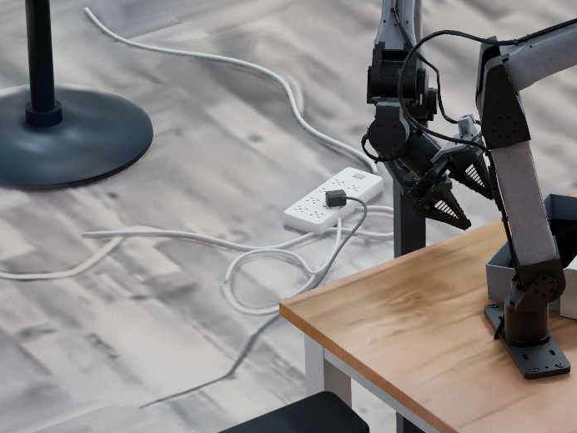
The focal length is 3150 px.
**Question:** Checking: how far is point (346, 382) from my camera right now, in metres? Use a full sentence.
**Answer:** From where the picture was taken, point (346, 382) is about 4.67m away.

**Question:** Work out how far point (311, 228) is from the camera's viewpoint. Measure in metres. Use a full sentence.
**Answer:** Looking through the camera, point (311, 228) is about 6.30m away.

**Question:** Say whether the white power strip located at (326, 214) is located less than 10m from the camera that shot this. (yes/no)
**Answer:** Yes.

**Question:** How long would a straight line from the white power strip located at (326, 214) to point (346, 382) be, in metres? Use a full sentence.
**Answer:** A straight line from the white power strip located at (326, 214) to point (346, 382) would be 1.66m long.

